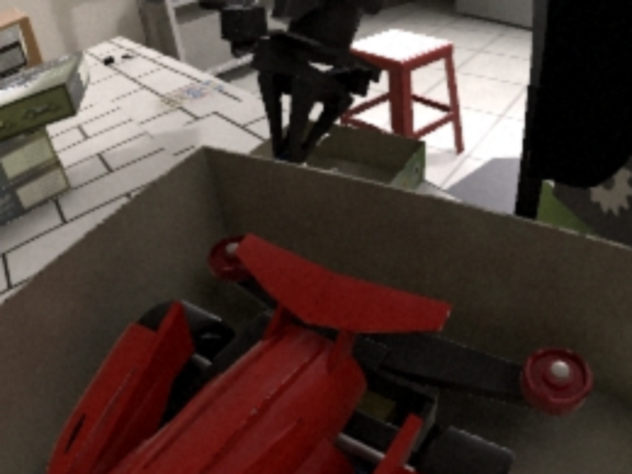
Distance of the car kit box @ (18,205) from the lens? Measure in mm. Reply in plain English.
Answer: Estimated at 500 mm.
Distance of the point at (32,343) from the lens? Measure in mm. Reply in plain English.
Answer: Estimated at 91 mm.
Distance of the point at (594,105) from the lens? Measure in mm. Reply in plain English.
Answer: Estimated at 16 mm.
